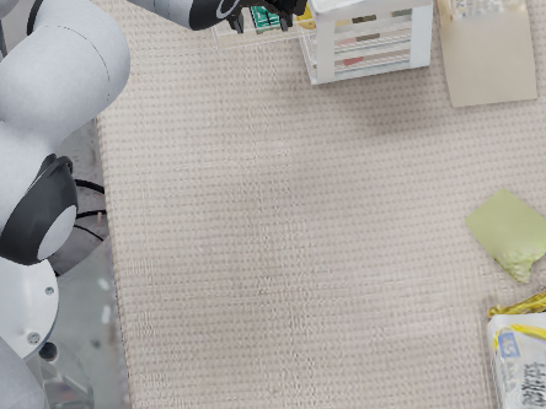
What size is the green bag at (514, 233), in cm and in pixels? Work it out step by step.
Real size: about 9.9 cm
Opposite edges: (483, 202), (538, 257)
Apparent size = sqrt((538 - 483)^2 + (257 - 202)^2) = 78 px
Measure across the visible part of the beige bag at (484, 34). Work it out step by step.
Real size: about 11.3 cm
Opposite edges: (441, 40), (529, 28)
Apparent size = sqrt((529 - 441)^2 + (40 - 28)^2) = 89 px
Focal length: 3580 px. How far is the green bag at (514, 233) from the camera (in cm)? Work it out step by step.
Distance = focal length * real size / apparent size = 3580 * 9.9 / 78 = 454.4 cm
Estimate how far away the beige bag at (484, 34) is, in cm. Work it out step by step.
Distance = focal length * real size / apparent size = 3580 * 11.3 / 89 = 454.5 cm
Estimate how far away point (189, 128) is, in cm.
446.3
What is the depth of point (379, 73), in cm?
450.1
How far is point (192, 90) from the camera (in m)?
4.485
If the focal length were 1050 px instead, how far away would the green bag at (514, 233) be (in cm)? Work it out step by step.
Distance = focal length * real size / apparent size = 1050 * 9.9 / 78 = 133.3 cm
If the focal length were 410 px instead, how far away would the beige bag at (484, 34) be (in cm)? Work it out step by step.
Distance = focal length * real size / apparent size = 410 * 11.3 / 89 = 52.1 cm
